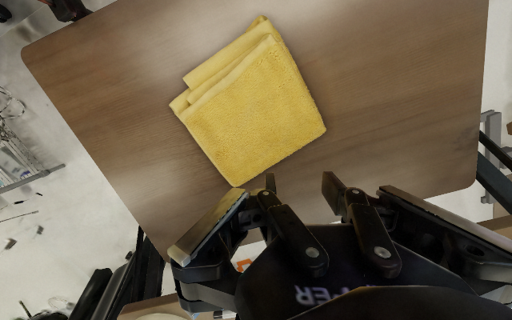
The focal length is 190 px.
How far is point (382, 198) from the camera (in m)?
0.114
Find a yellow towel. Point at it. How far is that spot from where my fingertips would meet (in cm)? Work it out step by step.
Where the fingertips would meet: at (297, 180), depth ~ 17.1 cm
Yellow towel: at (256, 82), depth ~ 26.2 cm
Forward = object depth - fingertip depth = 26.2 - 17.1 = 9.1 cm
Right of the fingertips ~ -3.7 cm
Down from the fingertips ~ -12.6 cm
Total distance = sqrt(forward**2 + right**2 + down**2) = sqrt(9.1**2 + (-3.7)**2 + (-12.6)**2) = 16.0 cm
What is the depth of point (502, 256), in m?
0.070
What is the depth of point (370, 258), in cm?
6.9
